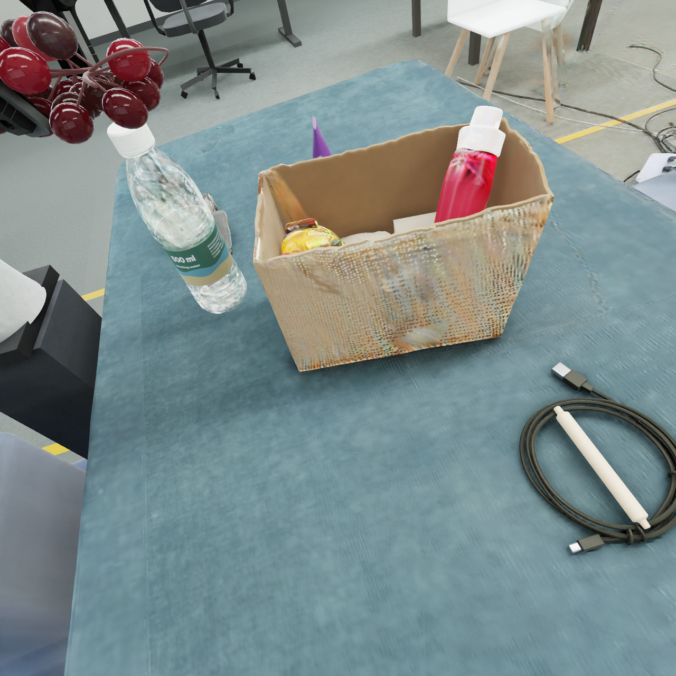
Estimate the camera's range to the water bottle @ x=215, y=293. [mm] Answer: Approx. 462 millimeters
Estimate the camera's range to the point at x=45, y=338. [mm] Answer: Approx. 535 millimeters
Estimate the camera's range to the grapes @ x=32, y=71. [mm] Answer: Approx. 192 millimeters
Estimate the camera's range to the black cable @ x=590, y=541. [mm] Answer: Approx. 277 millimeters
